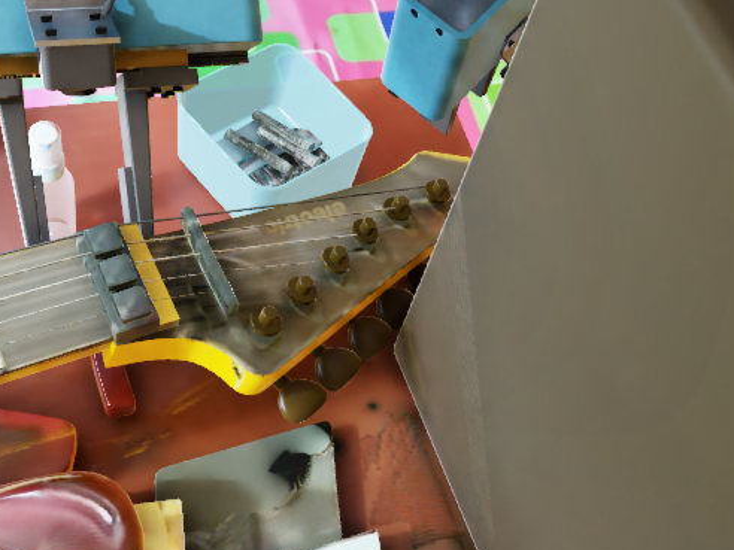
Question: Is the yellow electric guitar at (220,282) more than 28 inches from where the picture was taken? Answer in JSON.
Answer: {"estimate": false}

Question: Is pixel (279,330) more than 40 inches from where the picture was taken? Answer in JSON.
Answer: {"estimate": false}

Question: Is pixel (566,169) more than 30 inches from where the picture was taken? Answer in JSON.
Answer: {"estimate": false}

Question: Is pixel (570,373) more than 11 inches from where the picture was taken? Answer in JSON.
Answer: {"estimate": true}

Question: Is pixel (408,206) more than 13 inches from where the picture was taken? Answer in JSON.
Answer: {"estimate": true}

Question: Is pixel (485,102) more than 100 inches from where the picture was taken? Answer in JSON.
Answer: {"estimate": false}

Question: I need to know: is pixel (230,432) over 30 inches from the camera? Answer in JSON.
Answer: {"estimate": false}

Question: I'd like to know the distance between the yellow electric guitar at (220,282) and pixel (485,102). Measure in inches. Answer in JSON.
Answer: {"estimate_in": 69}

